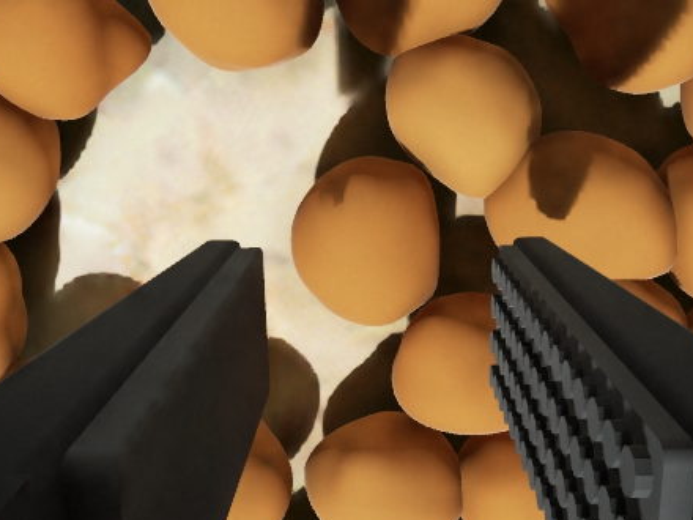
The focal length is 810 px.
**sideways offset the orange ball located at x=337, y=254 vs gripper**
left: 0.7 centimeters

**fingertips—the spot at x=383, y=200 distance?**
3.3 centimeters

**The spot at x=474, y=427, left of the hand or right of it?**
right

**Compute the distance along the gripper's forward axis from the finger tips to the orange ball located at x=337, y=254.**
2.9 centimeters

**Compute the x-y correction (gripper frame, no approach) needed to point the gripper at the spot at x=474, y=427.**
right: 1.7 centimeters, down: 3.0 centimeters

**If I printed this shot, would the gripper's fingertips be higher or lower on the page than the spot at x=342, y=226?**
lower

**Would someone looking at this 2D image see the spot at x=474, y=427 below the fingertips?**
yes

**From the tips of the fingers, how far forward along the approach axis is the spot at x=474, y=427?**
3.2 centimeters

